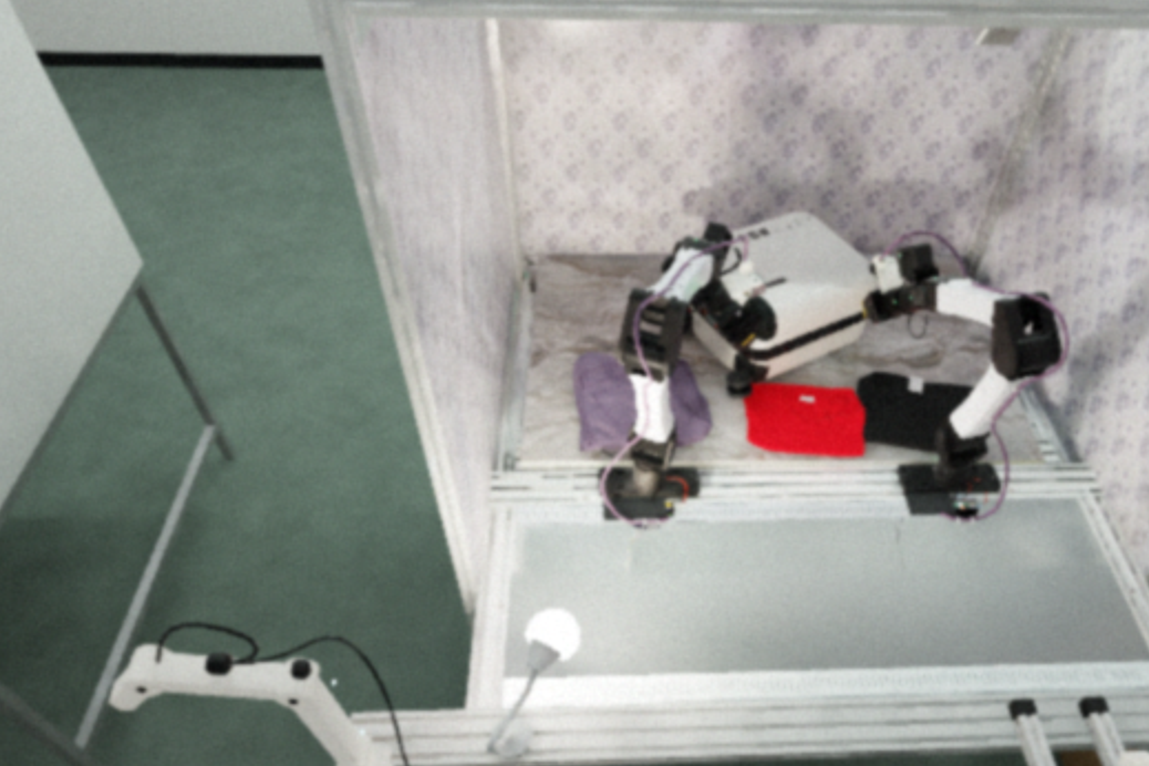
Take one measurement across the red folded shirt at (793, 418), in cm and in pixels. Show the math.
Actual size ≈ 24.9 cm
Endpoints: (746, 415), (863, 423)
Apparent size = √((863 - 746)² + (423 - 415)²) = 117 px
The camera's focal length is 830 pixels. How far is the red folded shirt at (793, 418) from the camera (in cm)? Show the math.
Depth = focal length · actual size / apparent size = 830 · 24.9 / 117 = 176.6 cm
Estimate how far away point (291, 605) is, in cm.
234.1
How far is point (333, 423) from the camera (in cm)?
280.0
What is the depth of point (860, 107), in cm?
190.4
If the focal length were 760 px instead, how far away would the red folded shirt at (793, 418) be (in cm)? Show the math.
Depth = focal length · actual size / apparent size = 760 · 24.9 / 117 = 161.7 cm
